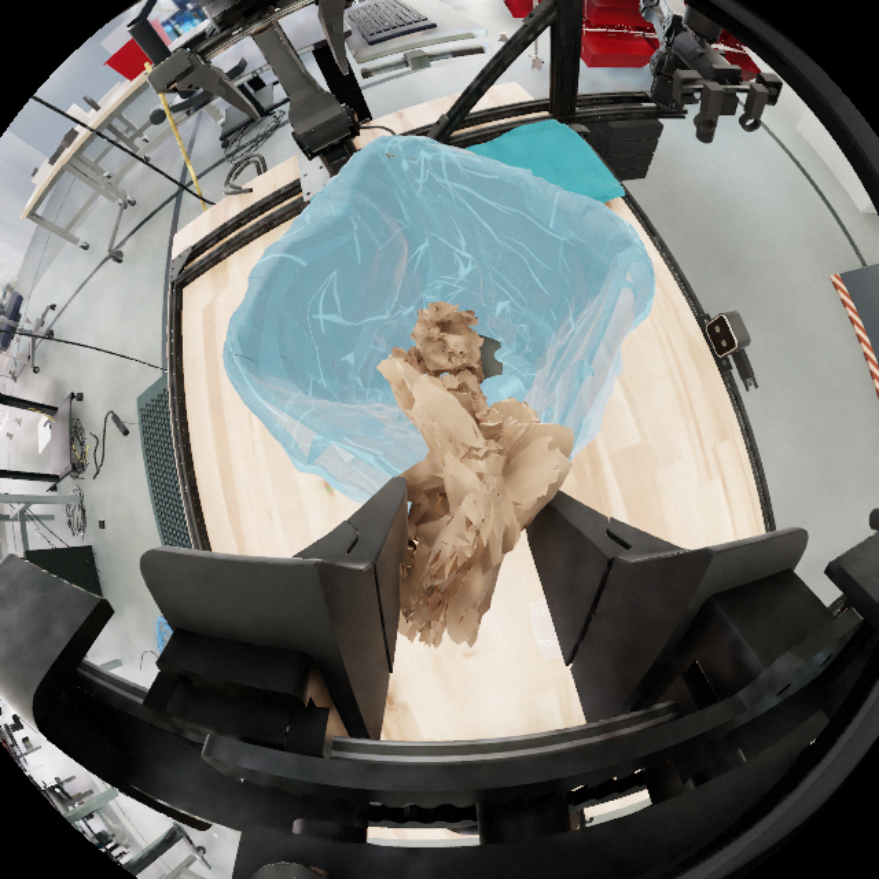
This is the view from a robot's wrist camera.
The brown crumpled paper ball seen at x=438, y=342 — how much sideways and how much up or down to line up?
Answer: 0.3 centimetres left and 1.7 centimetres up, roughly.
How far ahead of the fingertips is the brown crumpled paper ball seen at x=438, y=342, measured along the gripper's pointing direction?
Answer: That'd be 25.3 centimetres.
